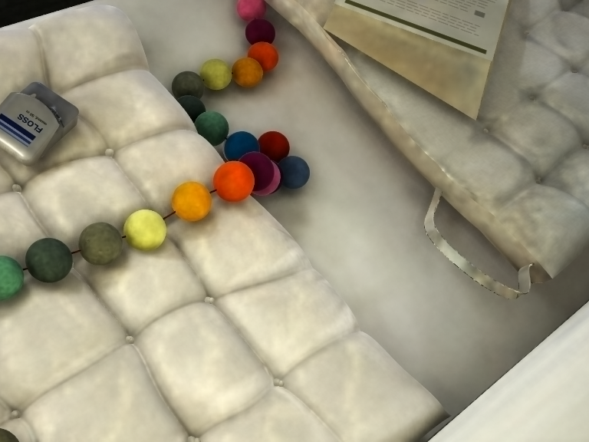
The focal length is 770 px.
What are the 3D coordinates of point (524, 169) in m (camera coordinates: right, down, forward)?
(0.185, -0.041, 0.628)

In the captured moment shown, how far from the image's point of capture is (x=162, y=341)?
452 millimetres

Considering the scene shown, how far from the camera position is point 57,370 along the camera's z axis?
1.394 feet

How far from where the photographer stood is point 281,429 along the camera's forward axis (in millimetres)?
437

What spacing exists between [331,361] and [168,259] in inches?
4.76

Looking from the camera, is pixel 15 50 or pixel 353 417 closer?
pixel 353 417

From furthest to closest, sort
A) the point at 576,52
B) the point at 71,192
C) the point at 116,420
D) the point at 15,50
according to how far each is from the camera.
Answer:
the point at 576,52, the point at 15,50, the point at 71,192, the point at 116,420

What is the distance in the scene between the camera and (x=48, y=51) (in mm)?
552

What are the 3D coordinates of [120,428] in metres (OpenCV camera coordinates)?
(-0.094, 0.112, 0.409)

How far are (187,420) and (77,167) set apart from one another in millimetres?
182

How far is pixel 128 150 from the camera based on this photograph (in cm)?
52.6

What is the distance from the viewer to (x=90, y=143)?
0.52m

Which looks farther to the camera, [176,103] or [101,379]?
[176,103]

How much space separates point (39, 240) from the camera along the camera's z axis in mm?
446

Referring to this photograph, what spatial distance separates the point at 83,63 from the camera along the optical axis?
0.55 metres

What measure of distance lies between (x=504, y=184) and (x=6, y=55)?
38.7cm

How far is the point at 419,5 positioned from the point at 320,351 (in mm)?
330

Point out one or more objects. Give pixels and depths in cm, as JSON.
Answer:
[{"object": "colourful felt ball garland", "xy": [44, 259], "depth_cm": 43.8}]
